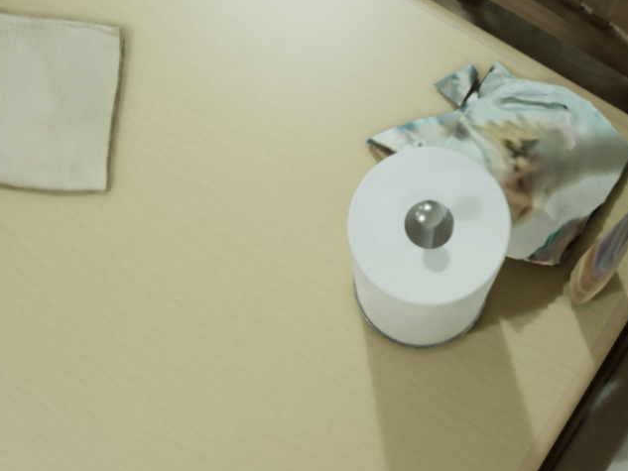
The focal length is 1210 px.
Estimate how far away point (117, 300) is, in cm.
131.4
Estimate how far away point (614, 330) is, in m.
1.300
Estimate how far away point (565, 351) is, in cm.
129.5
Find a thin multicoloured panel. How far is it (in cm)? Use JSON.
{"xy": [619, 236], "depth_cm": 107.8}
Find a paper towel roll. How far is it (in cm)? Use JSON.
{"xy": [462, 268], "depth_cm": 102.1}
